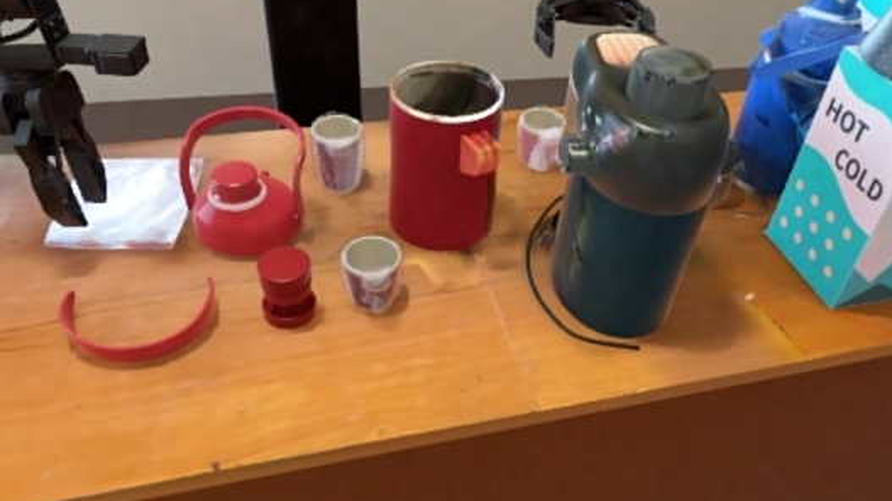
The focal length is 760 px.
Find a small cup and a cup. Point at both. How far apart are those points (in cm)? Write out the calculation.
Small cup: pixel (368, 285), depth ≈ 81.0 cm
Cup: pixel (334, 171), depth ≈ 99.4 cm
Offset across the image ≈ 16.1 cm
Depth offset = 99.4 − 81.0 = 18.4 cm
Distance = √(offset across the image² + depth offset²) = √(16.1² + 18.4²) = 24.4 cm
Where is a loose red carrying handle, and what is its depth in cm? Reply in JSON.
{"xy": [176, 341], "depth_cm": 78.7}
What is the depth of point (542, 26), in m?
0.978
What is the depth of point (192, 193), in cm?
93.8
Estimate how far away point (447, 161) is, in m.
0.861
